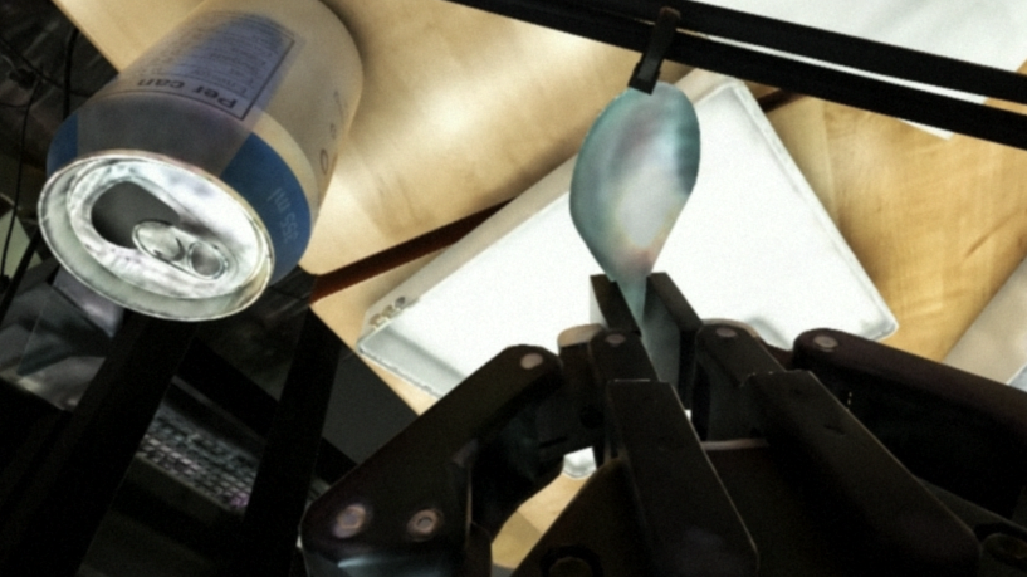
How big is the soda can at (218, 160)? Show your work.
Real span ≈ 12.0 cm
Edge pixels: (79, 280), (354, 44)
Span in the image = sqrt((354 - 79)^2 + (280 - 44)^2) = 362 px
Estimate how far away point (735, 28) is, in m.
0.087
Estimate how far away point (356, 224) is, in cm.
29.5
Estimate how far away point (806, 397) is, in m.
0.092
